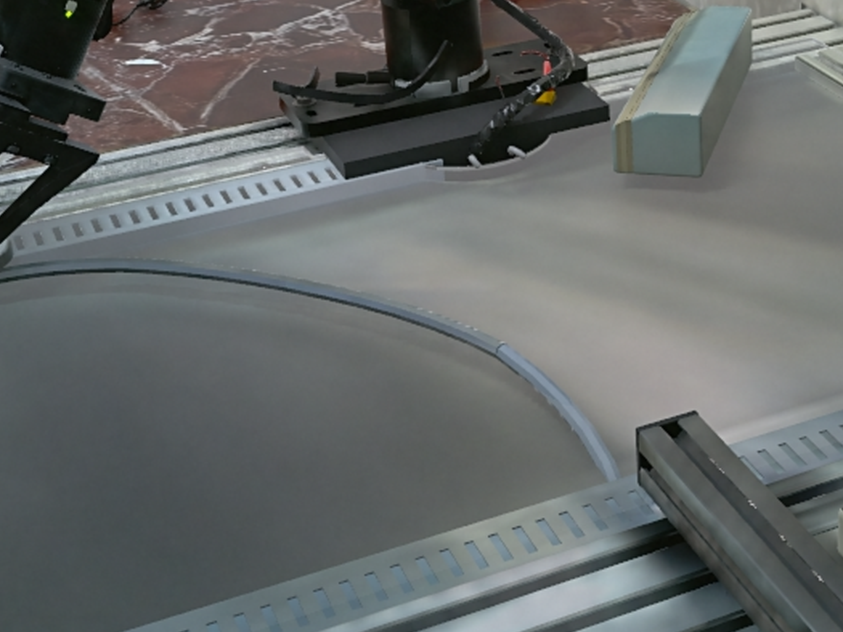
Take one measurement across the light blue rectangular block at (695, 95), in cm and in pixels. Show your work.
True span ≈ 6.2 cm
Opposite edges: (644, 73), (730, 110)
Apparent span = √((730 − 644)² + (110 − 73)²) = 94 px
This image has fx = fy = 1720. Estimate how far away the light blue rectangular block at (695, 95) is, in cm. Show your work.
Depth = focal length × true span ÷ apparent span = 1720 × 6.2 ÷ 94 = 113.4 cm
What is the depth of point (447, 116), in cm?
111.8
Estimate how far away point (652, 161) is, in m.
1.048
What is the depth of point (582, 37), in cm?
128.1
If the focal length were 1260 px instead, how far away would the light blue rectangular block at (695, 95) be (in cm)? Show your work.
Depth = focal length × true span ÷ apparent span = 1260 × 6.2 ÷ 94 = 83.1 cm
